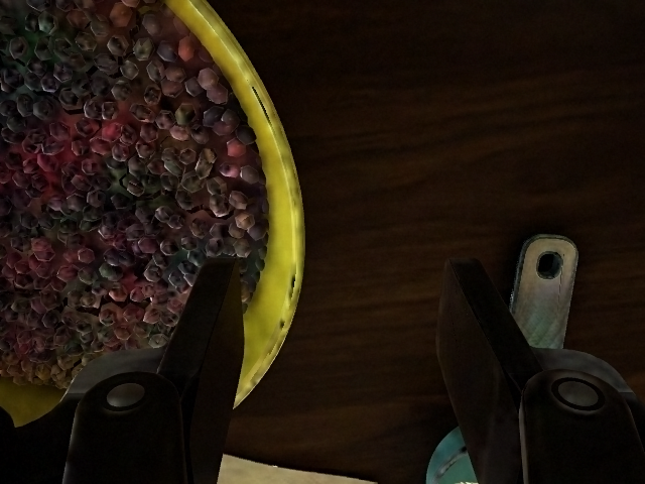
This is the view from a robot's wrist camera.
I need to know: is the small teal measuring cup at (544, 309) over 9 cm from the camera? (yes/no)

Yes.

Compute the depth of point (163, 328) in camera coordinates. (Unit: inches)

7.5 in.

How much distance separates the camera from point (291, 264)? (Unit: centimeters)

15.9 cm.

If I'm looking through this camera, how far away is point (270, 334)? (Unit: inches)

6.7 in.

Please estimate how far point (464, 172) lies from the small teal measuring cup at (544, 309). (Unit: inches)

2.4 in.

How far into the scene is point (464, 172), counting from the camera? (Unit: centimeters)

21.6 cm.

